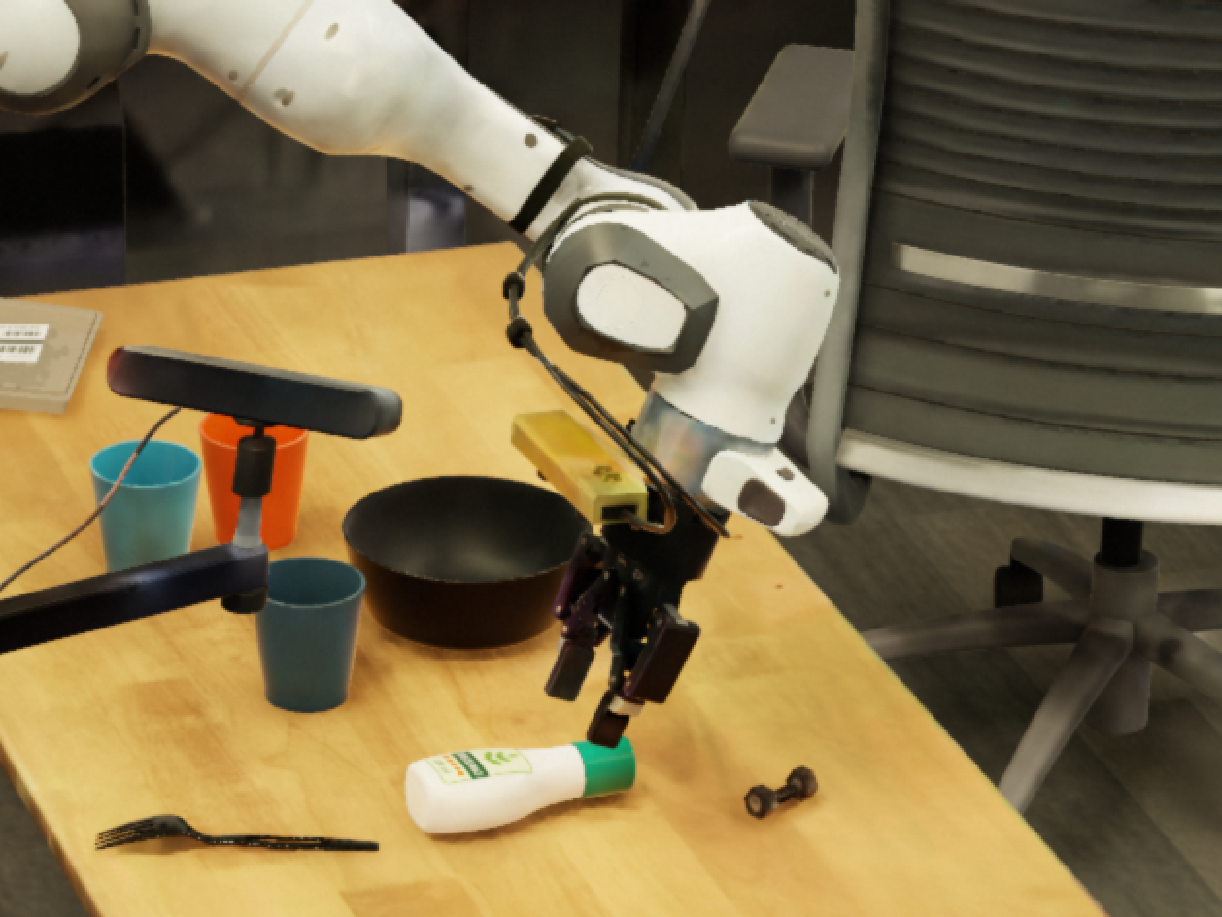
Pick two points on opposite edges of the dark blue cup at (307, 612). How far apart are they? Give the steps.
True span ~ 10.5 cm
Edge pixels: (293, 711), (315, 558)
Span in pixels = sqrt((315 - 293)**2 + (711 - 558)**2) = 155 px
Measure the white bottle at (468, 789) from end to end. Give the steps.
True span ~ 11.6 cm
Edge pixels: (406, 797), (584, 777)
Span in pixels = sqrt((584 - 406)**2 + (797 - 777)**2) = 179 px
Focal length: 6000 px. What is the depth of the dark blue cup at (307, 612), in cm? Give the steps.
Distance = focal length * true span / span in pixels = 6000 * 10.5 / 155 = 406.5 cm
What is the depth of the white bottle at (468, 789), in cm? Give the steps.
Distance = focal length * true span / span in pixels = 6000 * 11.6 / 179 = 388.8 cm
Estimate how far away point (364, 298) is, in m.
4.602
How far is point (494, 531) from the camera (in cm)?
416.1
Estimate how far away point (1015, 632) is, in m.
5.456
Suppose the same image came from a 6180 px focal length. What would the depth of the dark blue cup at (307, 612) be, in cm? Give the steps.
Distance = focal length * true span / span in pixels = 6180 * 10.5 / 155 = 418.6 cm
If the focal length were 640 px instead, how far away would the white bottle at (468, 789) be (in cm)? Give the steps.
Distance = focal length * true span / span in pixels = 640 * 11.6 / 179 = 41.5 cm
